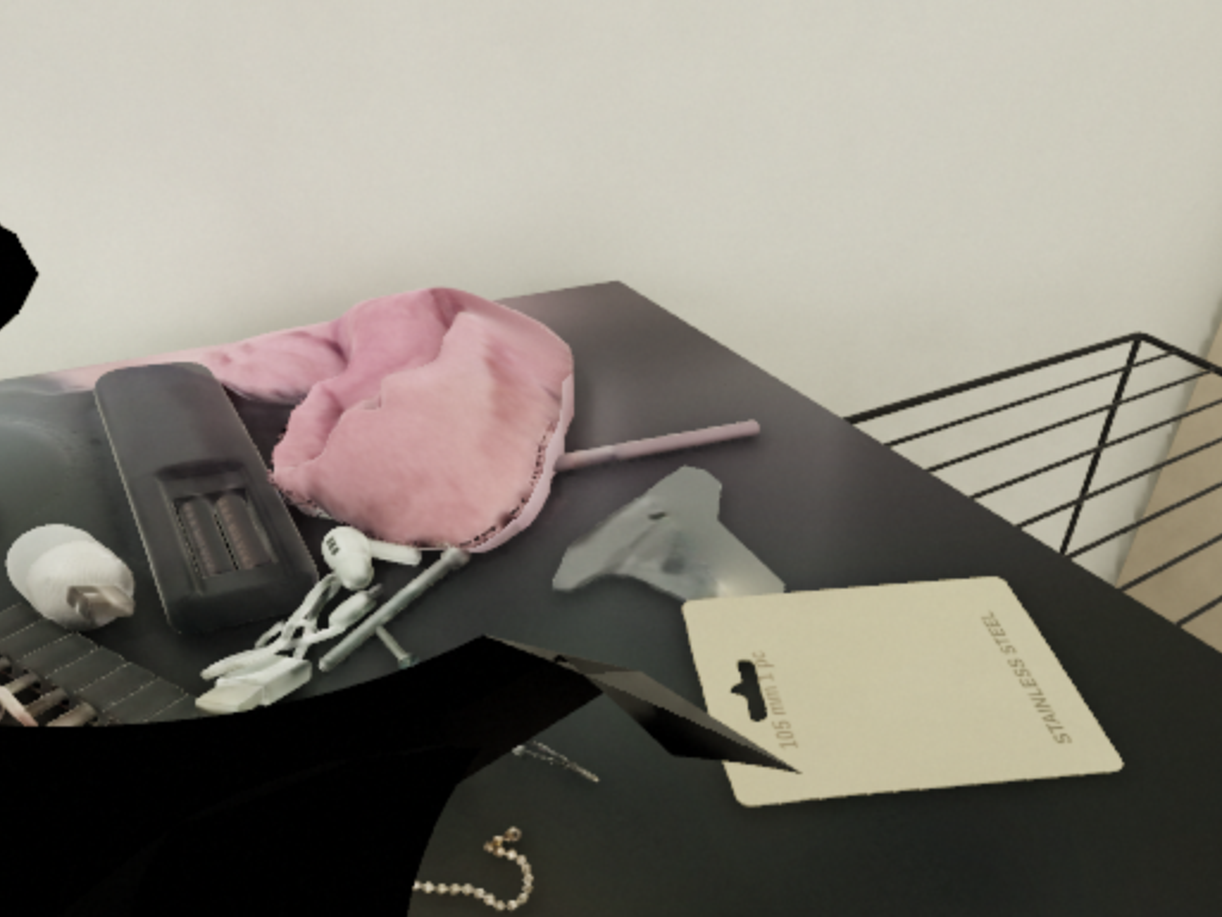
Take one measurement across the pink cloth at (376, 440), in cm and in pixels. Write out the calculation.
Actual size ≈ 12.5 cm
Opposite edges: (267, 476), (573, 378)
Apparent size = √((573 - 267)² + (476 - 378)²) = 321 px
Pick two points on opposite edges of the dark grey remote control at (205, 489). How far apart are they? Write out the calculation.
Actual size ≈ 4.6 cm
Opposite edges: (133, 514), (266, 470)
Apparent size = √((266 - 133)² + (514 - 470)²) = 140 px
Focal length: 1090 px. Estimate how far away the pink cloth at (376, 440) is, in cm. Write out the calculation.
Depth = focal length × actual size / apparent size = 1090 × 12.5 / 321 = 42.4 cm
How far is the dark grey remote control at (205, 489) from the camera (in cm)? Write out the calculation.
Depth = focal length × actual size / apparent size = 1090 × 4.6 / 140 = 35.8 cm
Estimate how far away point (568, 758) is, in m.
0.31
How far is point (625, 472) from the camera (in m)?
0.44
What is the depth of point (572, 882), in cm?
27.7
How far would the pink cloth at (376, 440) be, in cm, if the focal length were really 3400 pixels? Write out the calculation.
Depth = focal length × actual size / apparent size = 3400 × 12.5 / 321 = 132.4 cm
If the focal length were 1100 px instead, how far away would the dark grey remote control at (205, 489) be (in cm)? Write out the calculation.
Depth = focal length × actual size / apparent size = 1100 × 4.6 / 140 = 36.1 cm
